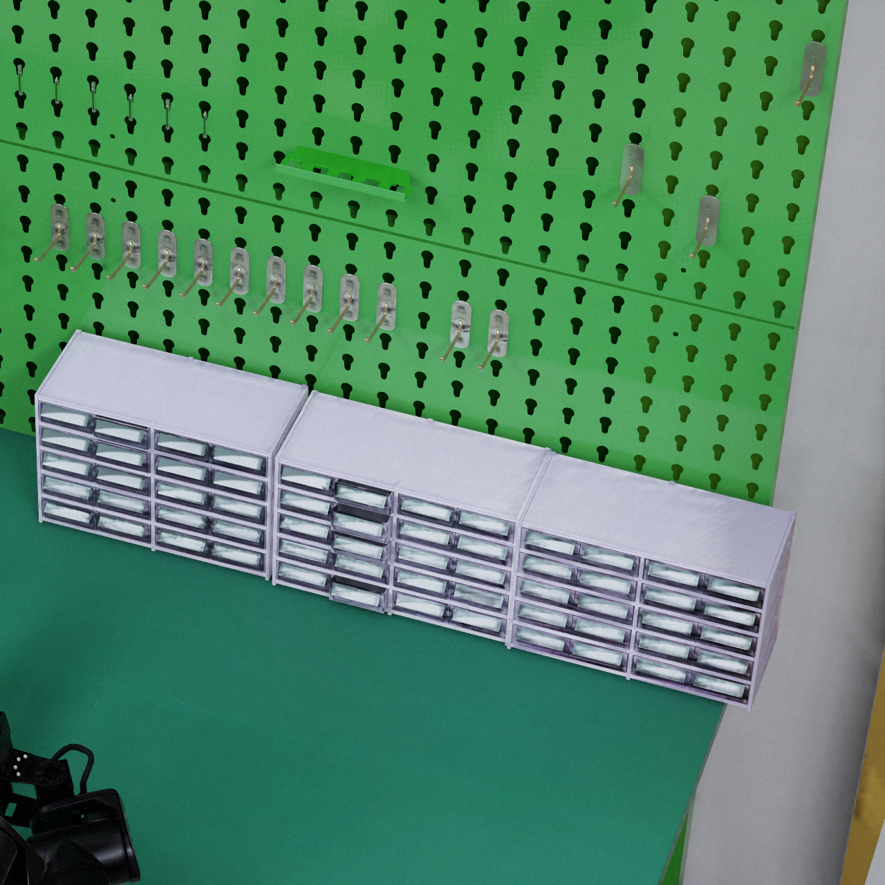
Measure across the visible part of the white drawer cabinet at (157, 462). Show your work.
Real size ≈ 26.2 cm
Opposite edges: (138, 544), (184, 356)
Size in the image = sqrt((184 - 138)^2 + (544 - 356)^2) = 194 px
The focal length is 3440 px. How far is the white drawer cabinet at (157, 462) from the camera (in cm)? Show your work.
Distance from the camera = focal length * real size / size in the image = 3440 * 26.2 / 194 = 464.6 cm
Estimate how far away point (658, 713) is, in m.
4.421
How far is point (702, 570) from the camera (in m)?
4.306
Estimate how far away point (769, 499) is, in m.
4.417
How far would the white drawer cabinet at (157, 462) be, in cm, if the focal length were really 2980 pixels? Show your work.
Distance from the camera = focal length * real size / size in the image = 2980 * 26.2 / 194 = 402.5 cm
